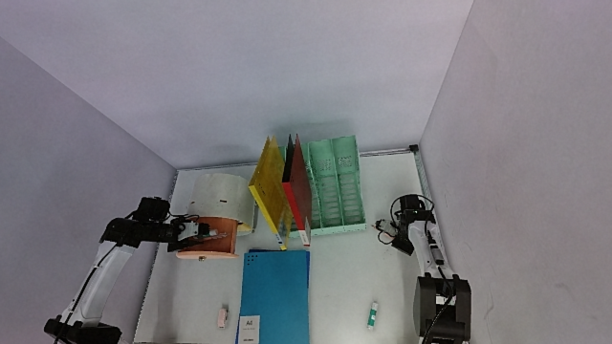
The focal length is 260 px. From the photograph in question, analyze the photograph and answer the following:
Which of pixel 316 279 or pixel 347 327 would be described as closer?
pixel 347 327

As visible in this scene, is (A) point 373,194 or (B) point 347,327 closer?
(B) point 347,327

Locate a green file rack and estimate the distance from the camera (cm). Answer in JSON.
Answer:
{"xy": [339, 148], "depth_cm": 93.2}

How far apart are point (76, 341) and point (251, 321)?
47.8cm

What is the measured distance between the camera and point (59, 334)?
54.2 centimetres

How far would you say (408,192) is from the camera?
3.364 ft

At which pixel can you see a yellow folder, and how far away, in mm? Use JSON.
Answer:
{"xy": [273, 198], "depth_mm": 820}

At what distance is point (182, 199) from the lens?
1.198 metres

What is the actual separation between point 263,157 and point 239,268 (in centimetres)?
48.7

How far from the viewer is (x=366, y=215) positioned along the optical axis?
1013 mm

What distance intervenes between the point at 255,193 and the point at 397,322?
62.4 cm

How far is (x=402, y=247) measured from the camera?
0.825 meters

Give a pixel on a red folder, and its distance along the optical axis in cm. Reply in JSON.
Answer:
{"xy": [297, 204], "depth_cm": 75.6}

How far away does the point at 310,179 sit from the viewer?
44.25 inches

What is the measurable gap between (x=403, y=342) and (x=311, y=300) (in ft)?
1.030

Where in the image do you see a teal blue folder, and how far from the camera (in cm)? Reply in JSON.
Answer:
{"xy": [277, 285], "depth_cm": 93.0}

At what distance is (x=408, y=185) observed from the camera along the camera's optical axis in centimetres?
103.8

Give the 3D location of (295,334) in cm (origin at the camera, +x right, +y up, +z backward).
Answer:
(-3.3, -54.0, -85.7)

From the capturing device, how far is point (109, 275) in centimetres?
61.3

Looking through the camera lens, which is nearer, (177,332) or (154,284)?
(177,332)

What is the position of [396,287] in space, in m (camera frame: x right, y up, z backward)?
(0.309, -0.394, -0.885)
